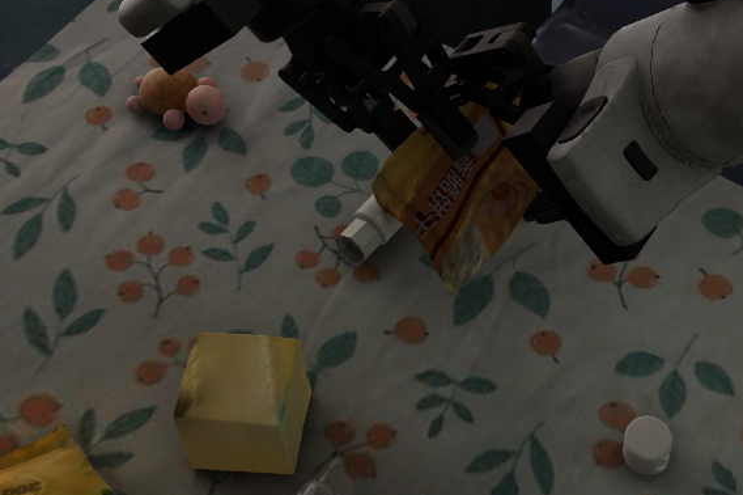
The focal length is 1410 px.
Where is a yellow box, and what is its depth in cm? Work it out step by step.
Location: (229, 417)
Edges: (237, 471), (246, 334)
Apparent size = sqrt((246 - 237)^2 + (471 - 334)^2) = 137 px
Real size: about 9.3 cm
Depth = focal length * real size / apparent size = 1410 * 9.3 / 137 = 95.7 cm
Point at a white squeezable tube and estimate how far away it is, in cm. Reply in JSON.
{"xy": [352, 244], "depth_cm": 105.6}
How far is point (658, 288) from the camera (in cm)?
104.0
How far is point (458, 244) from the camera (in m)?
0.853
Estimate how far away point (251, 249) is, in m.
1.073
